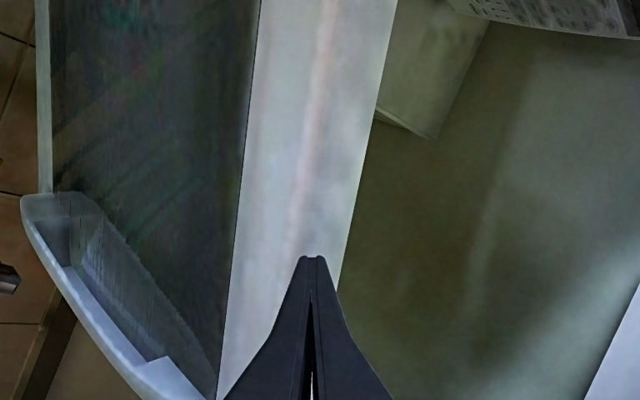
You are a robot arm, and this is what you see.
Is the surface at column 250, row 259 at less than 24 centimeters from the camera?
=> Yes.
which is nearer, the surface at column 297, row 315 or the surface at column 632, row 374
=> The surface at column 297, row 315.
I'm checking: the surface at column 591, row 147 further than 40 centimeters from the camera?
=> Yes.
